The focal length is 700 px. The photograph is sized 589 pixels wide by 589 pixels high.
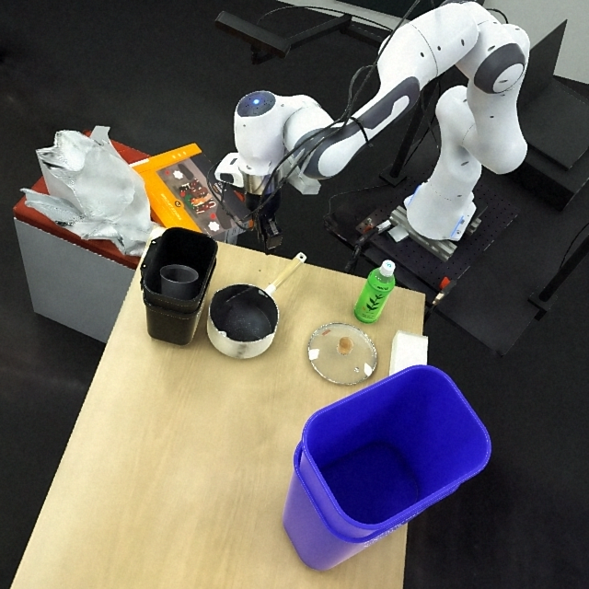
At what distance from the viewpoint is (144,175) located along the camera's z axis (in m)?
2.10

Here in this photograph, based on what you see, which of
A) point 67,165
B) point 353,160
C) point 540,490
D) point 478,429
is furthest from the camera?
point 353,160

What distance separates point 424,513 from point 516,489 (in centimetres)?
35.6

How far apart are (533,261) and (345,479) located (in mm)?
988

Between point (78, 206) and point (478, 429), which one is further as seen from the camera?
point (78, 206)

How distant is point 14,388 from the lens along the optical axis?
2.28m

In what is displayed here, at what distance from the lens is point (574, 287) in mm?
2980

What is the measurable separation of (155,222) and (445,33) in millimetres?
1085

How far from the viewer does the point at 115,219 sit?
191.2 centimetres

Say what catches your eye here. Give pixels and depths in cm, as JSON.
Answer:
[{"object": "white saucepan", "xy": [243, 316], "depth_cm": 170.0}, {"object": "green bottle", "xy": [366, 301], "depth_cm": 168.6}, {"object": "white plastic bag", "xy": [94, 186], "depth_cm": 182.1}, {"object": "black bin", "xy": [199, 247], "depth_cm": 158.8}, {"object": "glass pan lid", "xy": [333, 355], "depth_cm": 165.7}, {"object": "blue recycling bin", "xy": [360, 483], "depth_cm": 137.1}]

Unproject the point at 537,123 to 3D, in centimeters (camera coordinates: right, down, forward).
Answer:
(76.9, -54.0, 221.5)

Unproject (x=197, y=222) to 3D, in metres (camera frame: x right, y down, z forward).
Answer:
(-0.281, -0.209, 2.029)

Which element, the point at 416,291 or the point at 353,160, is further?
the point at 353,160

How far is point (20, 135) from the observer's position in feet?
9.53

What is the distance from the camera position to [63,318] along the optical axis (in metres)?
2.39

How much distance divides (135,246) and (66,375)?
657 mm

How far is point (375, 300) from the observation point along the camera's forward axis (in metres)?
1.67

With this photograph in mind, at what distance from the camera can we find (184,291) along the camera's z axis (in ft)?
4.99
